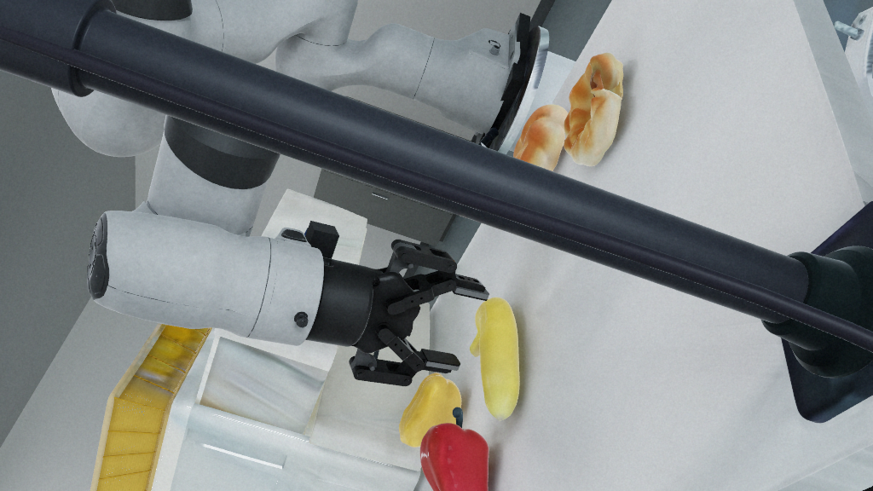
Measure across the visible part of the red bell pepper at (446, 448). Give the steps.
Actual span ≈ 6.5 cm
Edge pixels: (420, 448), (489, 448)
Apparent span = 489 - 420 = 69 px
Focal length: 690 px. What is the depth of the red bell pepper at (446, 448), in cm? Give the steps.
Depth = focal length × actual span / apparent span = 690 × 6.5 / 69 = 65.0 cm
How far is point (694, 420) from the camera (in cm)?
36.5
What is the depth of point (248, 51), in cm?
105.1
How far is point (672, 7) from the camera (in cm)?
58.6
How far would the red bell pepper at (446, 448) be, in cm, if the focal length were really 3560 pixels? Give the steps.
Depth = focal length × actual span / apparent span = 3560 × 6.5 / 69 = 335.4 cm
